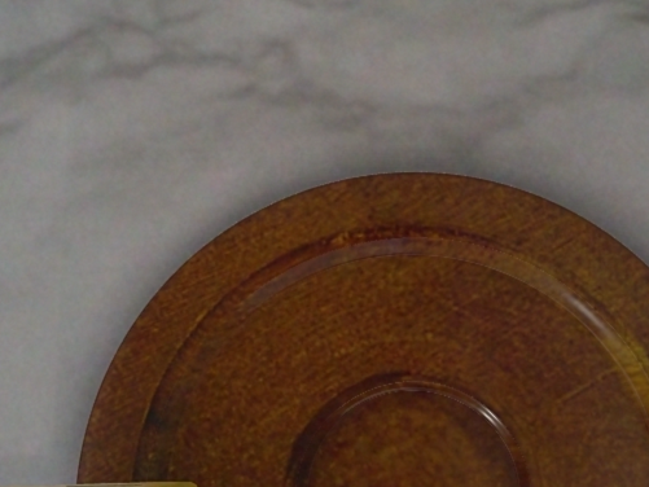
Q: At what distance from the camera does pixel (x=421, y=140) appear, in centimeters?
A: 13.2 cm
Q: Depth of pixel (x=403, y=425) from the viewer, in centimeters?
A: 11.7 cm
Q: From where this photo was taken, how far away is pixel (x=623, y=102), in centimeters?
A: 13.2 cm
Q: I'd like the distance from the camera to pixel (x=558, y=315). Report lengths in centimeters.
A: 11.8 cm
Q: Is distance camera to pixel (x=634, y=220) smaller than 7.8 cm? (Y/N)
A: N
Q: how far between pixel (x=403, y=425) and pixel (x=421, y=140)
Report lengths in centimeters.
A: 5.2 cm
